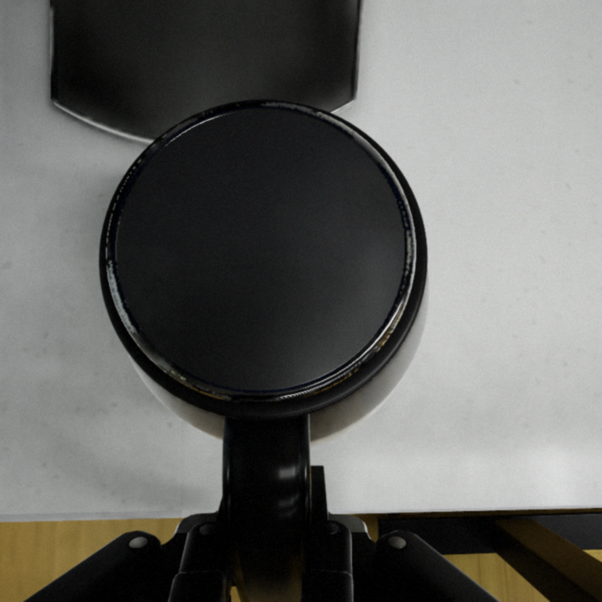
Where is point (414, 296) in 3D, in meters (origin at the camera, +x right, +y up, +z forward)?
(0.031, 0.001, 0.139)

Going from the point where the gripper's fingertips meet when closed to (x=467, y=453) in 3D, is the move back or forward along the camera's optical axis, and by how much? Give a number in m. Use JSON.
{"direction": "forward", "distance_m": 0.127}

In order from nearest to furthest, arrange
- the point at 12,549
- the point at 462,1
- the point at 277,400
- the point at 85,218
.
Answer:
1. the point at 277,400
2. the point at 85,218
3. the point at 462,1
4. the point at 12,549

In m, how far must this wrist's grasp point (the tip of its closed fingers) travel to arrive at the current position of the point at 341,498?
0.14

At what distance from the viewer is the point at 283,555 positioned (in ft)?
0.47

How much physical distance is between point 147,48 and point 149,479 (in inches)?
11.22

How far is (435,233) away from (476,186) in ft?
0.14

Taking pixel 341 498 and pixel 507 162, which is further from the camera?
pixel 507 162

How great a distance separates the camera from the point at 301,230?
132 mm

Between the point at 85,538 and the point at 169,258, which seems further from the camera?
the point at 85,538

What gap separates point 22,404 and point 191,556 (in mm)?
239

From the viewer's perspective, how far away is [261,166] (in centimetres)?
13.5

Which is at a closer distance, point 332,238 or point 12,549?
point 332,238

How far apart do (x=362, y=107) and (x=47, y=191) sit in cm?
22.3

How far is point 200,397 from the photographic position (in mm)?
135

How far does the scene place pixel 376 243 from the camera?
132mm

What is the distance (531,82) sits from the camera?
353mm

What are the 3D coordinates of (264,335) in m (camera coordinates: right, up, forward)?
(-0.009, -0.009, 0.128)

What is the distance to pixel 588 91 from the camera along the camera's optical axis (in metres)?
0.35

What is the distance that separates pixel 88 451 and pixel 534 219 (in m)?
0.33

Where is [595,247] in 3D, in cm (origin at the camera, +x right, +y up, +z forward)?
(19.7, 3.6, 33.6)

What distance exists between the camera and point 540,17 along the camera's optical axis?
361mm

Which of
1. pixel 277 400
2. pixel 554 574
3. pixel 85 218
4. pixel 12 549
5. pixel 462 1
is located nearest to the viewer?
pixel 277 400

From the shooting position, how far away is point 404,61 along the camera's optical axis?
355mm

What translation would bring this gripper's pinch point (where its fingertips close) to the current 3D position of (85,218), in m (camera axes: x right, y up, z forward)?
(-0.136, 0.127, 0.148)

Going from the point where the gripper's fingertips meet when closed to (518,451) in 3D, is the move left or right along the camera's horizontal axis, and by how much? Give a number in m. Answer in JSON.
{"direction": "right", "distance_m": 0.146}

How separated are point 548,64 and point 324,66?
0.524 feet
